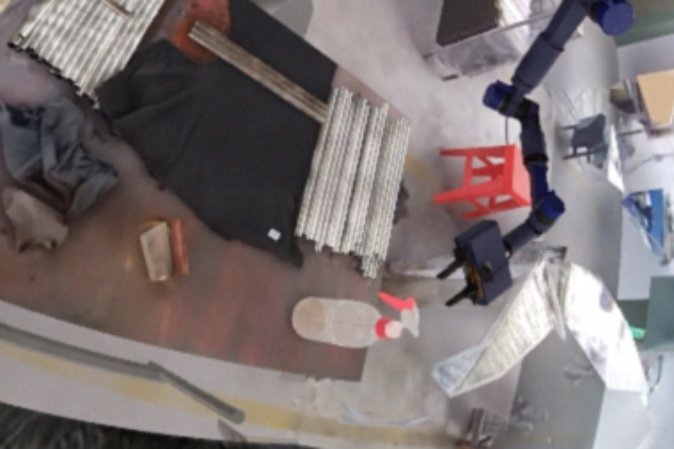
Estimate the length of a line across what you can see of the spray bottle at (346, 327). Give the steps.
Real size: about 8.3 cm
Opposite edges: (343, 345), (351, 300)
Apparent size = sqrt((351 - 343)^2 + (345 - 300)^2) = 46 px
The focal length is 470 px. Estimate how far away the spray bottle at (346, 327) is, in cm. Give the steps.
Depth = focal length * real size / apparent size = 470 * 8.3 / 46 = 84.8 cm
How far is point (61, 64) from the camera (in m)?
0.62
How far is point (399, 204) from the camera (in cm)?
112.1
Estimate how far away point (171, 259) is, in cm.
72.7
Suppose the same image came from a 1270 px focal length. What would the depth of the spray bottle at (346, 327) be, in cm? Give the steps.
Depth = focal length * real size / apparent size = 1270 * 8.3 / 46 = 229.2 cm
